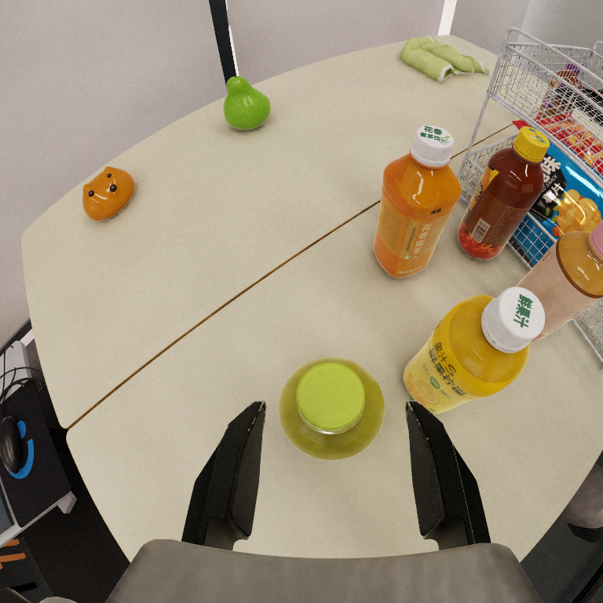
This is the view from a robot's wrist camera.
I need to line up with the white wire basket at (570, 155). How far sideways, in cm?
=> 20.9 cm right
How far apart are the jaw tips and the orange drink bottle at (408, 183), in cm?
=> 17.4 cm
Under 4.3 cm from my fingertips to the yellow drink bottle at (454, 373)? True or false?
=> false
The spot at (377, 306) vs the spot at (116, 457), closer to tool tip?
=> the spot at (377, 306)
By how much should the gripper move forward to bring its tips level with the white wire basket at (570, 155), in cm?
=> 17.3 cm
